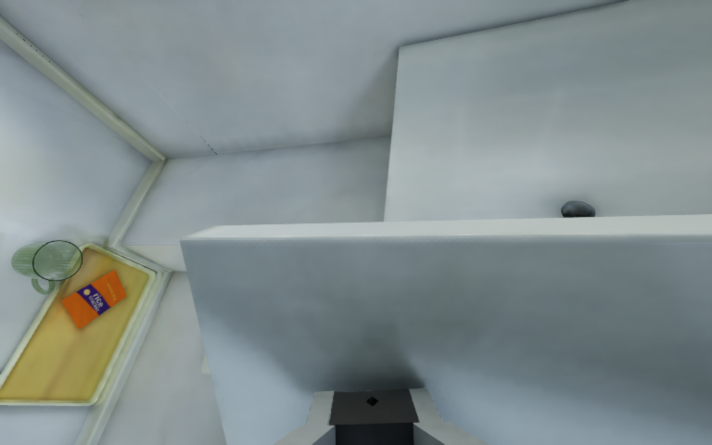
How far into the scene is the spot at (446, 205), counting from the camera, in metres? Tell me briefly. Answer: 0.360m from the camera.
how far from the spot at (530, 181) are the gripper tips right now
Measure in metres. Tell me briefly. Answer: 0.342m in a straight line.
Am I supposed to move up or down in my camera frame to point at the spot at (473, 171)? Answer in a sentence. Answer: That's a move up.
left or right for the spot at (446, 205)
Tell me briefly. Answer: Right, as far as I can tell.
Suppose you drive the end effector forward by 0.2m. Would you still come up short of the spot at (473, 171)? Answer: yes
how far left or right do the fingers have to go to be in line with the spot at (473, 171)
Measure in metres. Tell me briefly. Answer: For the spot at (473, 171): 0.136m to the right.
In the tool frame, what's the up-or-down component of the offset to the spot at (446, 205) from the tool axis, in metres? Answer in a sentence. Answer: The spot at (446, 205) is 0.087m up.
